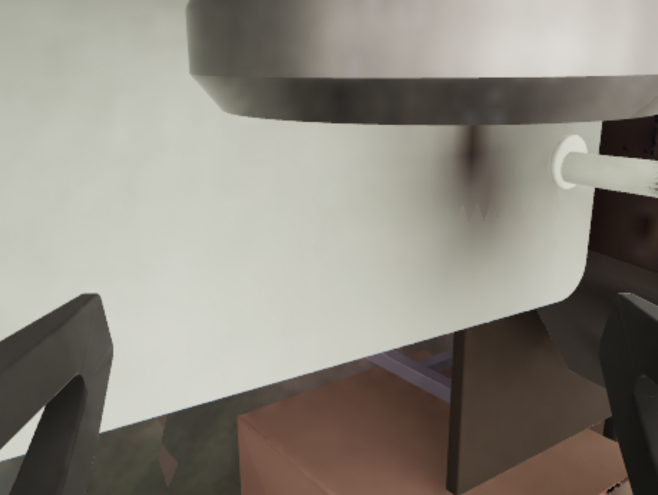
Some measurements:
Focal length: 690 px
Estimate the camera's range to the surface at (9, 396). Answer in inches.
The camera is 3.4 in from the surface at (9, 396).
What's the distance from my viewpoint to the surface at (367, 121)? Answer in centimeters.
It's 9.0 cm away.
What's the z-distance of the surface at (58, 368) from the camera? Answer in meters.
Approximately 0.101 m.
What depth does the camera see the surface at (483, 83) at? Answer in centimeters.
Close to 8.2 cm.
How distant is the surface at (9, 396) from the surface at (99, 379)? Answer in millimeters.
I'd say 31 mm.
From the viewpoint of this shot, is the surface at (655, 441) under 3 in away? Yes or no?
no
